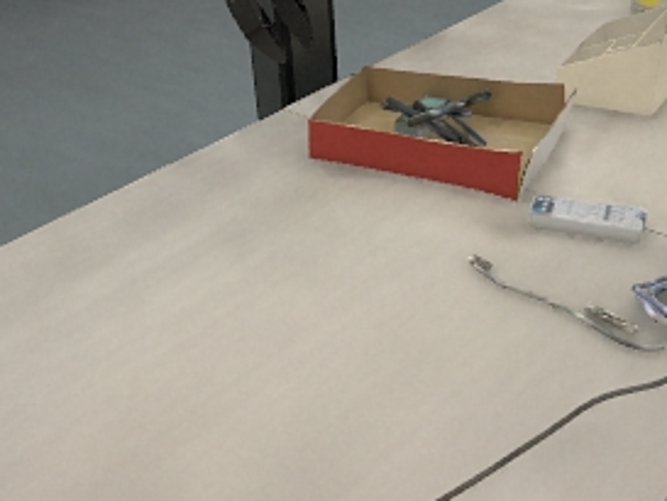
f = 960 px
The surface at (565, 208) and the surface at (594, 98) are 0.37 metres apart.
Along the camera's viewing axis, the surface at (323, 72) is 1.85 metres out.
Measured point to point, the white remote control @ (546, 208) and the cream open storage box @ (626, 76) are 0.37 metres apart.
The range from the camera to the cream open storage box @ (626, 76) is 1.48 metres.
